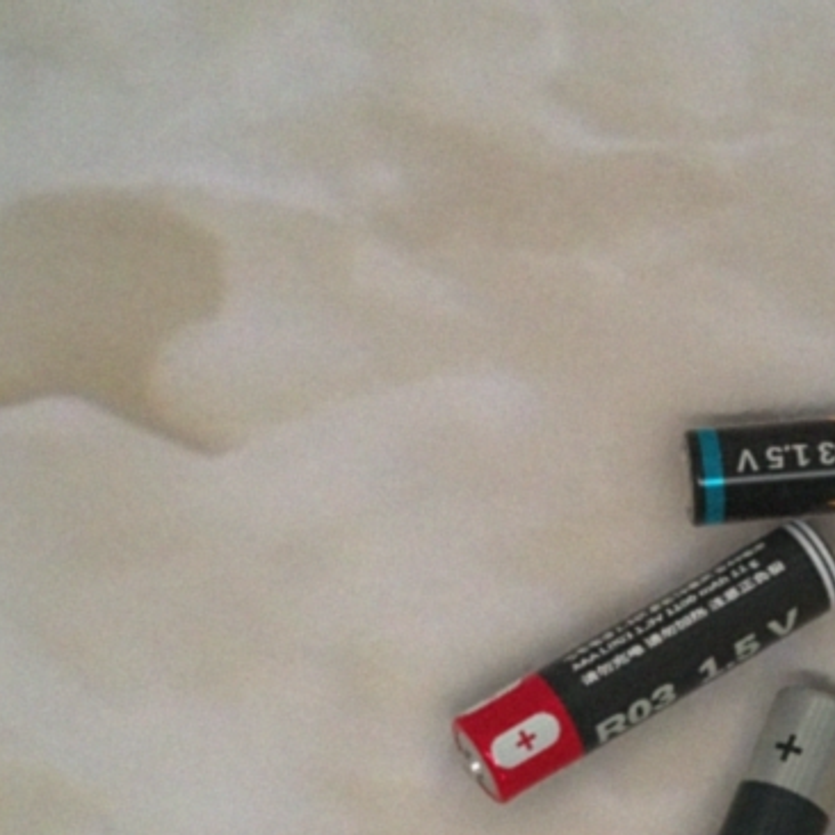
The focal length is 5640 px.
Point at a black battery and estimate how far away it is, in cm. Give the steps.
Position in the image: (785, 592)
Edge pixels: (463, 770), (832, 553)
Apparent size = sqrt((832 - 463)^2 + (770 - 553)^2) = 428 px
True size: about 4.3 cm
Depth = focal length * true size / apparent size = 5640 * 4.3 / 428 = 56.7 cm
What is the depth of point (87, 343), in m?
0.580
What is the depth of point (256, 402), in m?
0.579
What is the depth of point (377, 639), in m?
0.571
